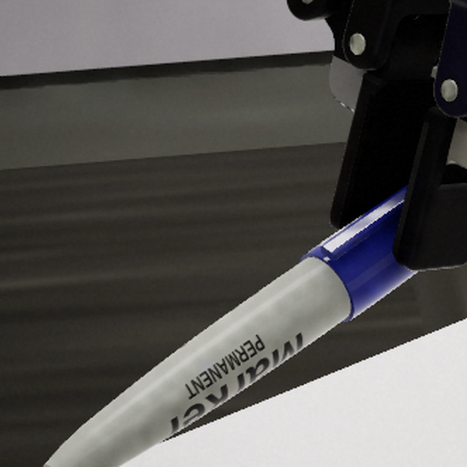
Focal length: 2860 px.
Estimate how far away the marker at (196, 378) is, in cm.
61.3
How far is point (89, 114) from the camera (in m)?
2.265
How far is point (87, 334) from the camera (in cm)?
200.7
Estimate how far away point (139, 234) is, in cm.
211.4
